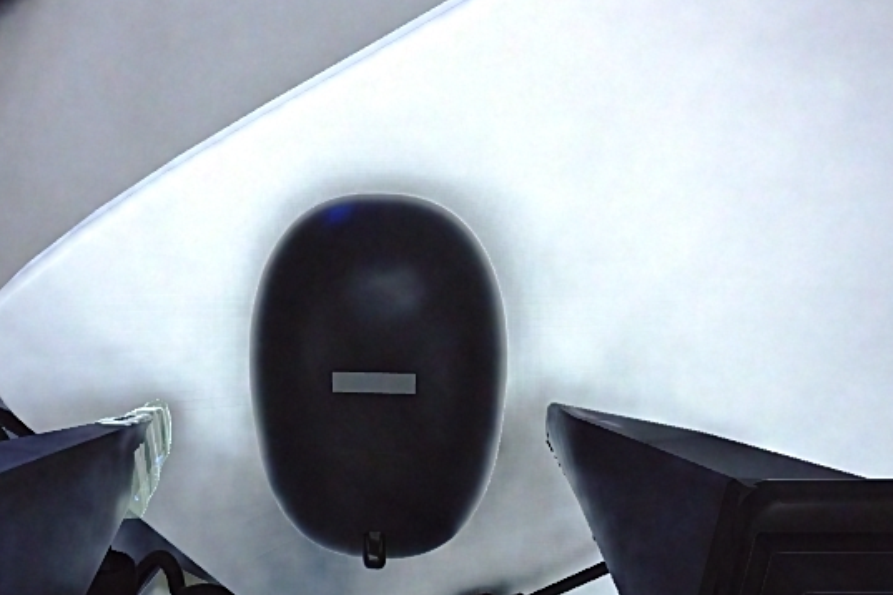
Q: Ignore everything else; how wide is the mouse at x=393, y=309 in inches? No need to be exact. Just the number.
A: 2
